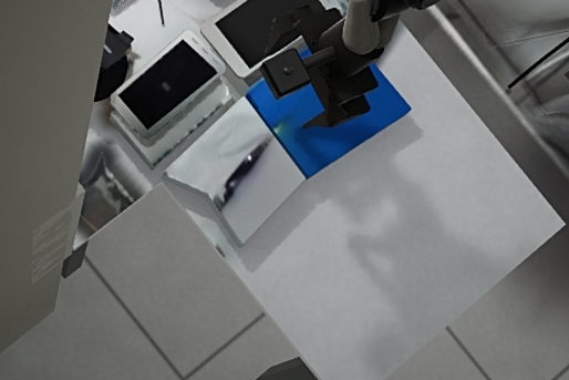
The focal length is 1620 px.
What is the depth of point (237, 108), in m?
1.92
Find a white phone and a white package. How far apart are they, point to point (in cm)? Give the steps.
White phone: pixel (189, 76), depth ≈ 190.4 cm
White package: pixel (225, 158), depth ≈ 190.3 cm
Offset across the image ≈ 10.5 cm
Depth offset = 190.4 - 190.3 = 0.1 cm
Total distance = √(offset across the image² + depth offset²) = √(10.5² + 0.1²) = 10.5 cm
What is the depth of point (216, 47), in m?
1.92
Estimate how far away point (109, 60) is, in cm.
186.0
